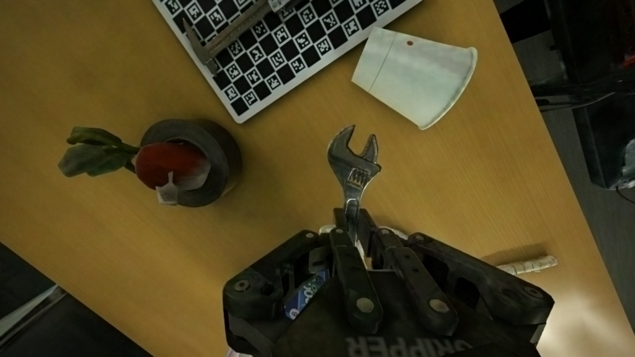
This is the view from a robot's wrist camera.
[request] Has the point at <134, 77> got more than 10 cm of space between it and the camera? Write 1 for yes and 0 for no.
[reply] 1
[request] What distance separates the cup at pixel <393, 75> from the camera? Roughly is fine. Reply in plain English.
[reply] Roughly 22 cm from the viewpoint.
[request] What's the range from the camera to the grey metal caliper at pixel <209, 52>? Roughly is fine. Reply in plain English.
[reply] I'd estimate 27 cm.
[request] Find the depth of the plush radish at pixel <166, 173>. Roughly is fine. Reply in plain English.
[reply] Roughly 23 cm.
[request] Estimate the camera's range to the point at <379, 127>. Roughly is fine. Reply in plain English.
[reply] Roughly 30 cm.
[request] The white rope at pixel <537, 266> is how far from the camera? Roughly is fine. Reply in plain English.
[reply] It's roughly 34 cm from the lens.
[request] What's the camera depth reading for the point at <234, 115>? Roughly is fine. Reply in plain English.
[reply] 30 cm from the camera.
[request] farther from camera: the point at <351, 204> or the point at <74, 185>? Reply in plain English.
[reply] The point at <74, 185>, by depth.
